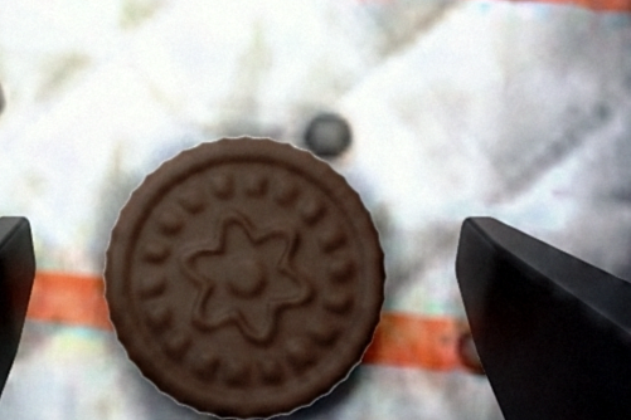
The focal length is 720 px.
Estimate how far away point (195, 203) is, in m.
0.120
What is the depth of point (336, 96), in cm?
13.4
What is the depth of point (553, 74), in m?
0.133
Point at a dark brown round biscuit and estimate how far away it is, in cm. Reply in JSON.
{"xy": [209, 248], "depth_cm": 11.9}
